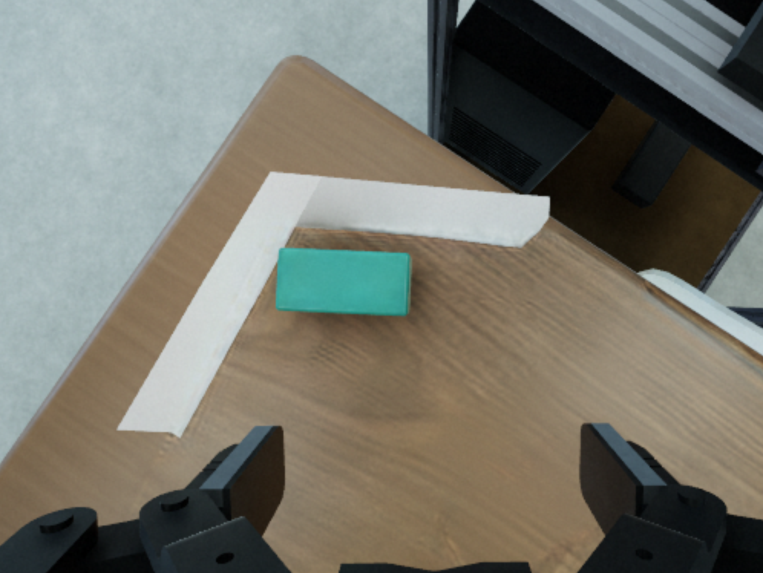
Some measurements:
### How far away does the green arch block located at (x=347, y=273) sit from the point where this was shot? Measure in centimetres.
22.0 centimetres

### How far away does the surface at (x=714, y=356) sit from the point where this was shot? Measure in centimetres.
25.0 centimetres

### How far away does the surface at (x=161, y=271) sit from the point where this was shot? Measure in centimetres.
24.9 centimetres

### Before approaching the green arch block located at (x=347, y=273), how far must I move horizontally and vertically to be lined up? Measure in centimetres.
left by 3.8 centimetres / up by 4.6 centimetres

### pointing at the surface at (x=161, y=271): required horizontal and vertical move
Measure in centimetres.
left by 13.8 centimetres / up by 4.4 centimetres

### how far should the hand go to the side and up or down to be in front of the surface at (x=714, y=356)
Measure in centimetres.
right by 14.6 centimetres / up by 0.1 centimetres

